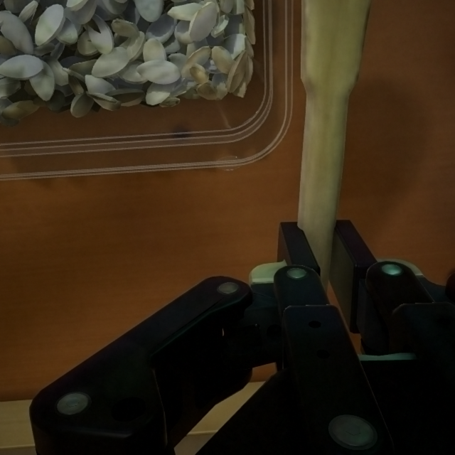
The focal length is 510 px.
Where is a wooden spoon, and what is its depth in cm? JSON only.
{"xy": [343, 47], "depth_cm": 13.0}
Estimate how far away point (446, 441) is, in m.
0.079
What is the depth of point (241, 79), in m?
0.229
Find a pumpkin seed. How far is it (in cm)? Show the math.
Pixel: (100, 88)
Edges: (85, 83), (112, 86)
Apparent size = √((112 − 85)² + (86 − 83)²) = 27 px
Actual size ≈ 1.2 cm
Depth = focal length × actual size / apparent size = 510 × 1.2 / 27 = 22.7 cm
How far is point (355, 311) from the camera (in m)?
0.143
